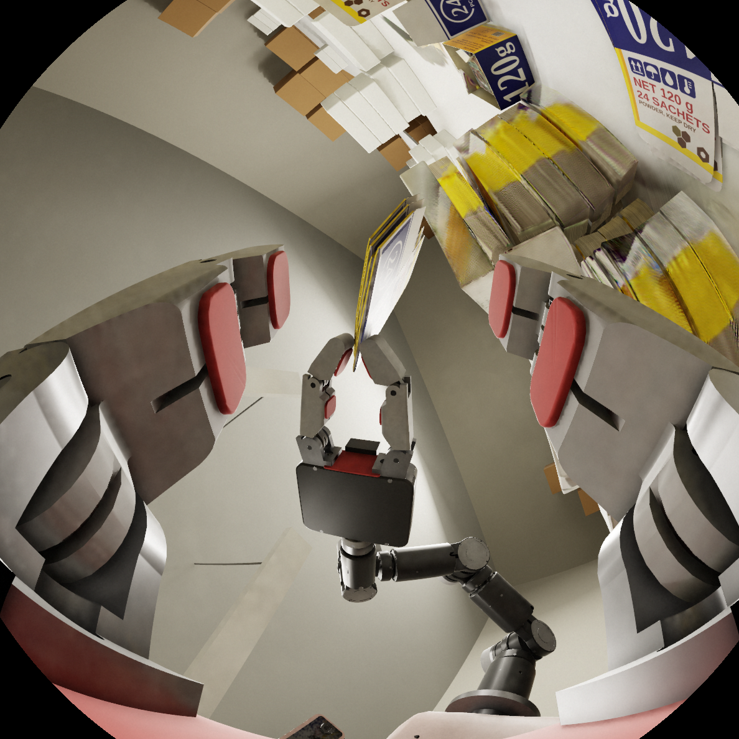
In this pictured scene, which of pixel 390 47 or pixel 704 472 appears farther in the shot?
pixel 390 47

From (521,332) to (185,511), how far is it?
1.96 meters

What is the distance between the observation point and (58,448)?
2.1cm

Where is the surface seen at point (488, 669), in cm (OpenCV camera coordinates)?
(22.3, 57.8, 36.3)

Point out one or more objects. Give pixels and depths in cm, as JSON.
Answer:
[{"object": "flat carton", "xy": [402, 257], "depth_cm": 28.3}]

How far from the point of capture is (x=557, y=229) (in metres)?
0.24

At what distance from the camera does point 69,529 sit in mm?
21

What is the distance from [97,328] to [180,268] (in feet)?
0.17

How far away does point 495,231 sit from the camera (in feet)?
0.93

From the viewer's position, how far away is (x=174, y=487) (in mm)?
1487

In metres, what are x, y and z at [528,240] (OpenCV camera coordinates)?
(0.156, -0.128, 0.259)

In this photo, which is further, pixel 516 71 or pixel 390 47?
pixel 390 47

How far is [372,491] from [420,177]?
0.42m

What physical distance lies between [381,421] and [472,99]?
69.4cm

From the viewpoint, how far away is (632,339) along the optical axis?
0.04 metres

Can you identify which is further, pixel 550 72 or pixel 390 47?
pixel 390 47

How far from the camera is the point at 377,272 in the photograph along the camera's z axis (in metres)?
0.22

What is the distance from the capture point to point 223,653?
539 mm
